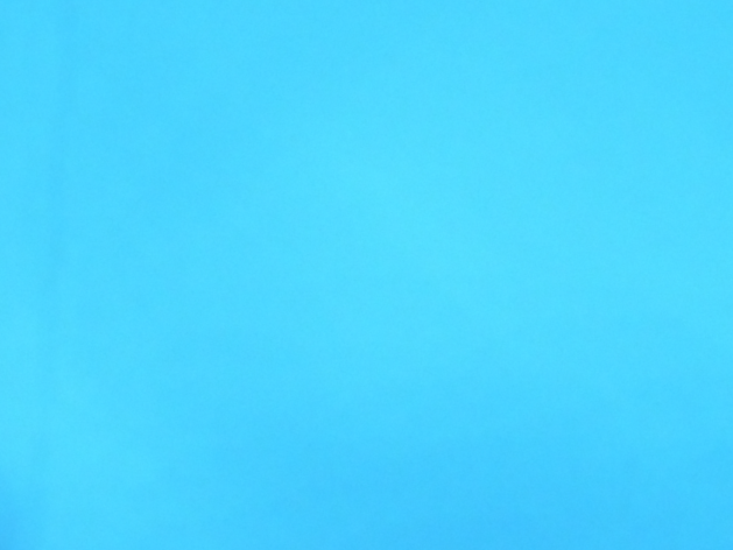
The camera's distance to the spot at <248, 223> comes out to 10.4 centimeters.
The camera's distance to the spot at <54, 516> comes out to 13.4 centimeters.
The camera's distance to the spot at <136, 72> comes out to 10.7 centimeters.
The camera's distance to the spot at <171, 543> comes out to 12.3 centimeters.
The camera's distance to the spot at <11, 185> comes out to 12.2 centimeters.
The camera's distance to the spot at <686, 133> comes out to 7.8 centimeters.
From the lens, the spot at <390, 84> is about 9.1 centimeters away.
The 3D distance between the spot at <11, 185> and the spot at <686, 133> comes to 6.8 centimeters.
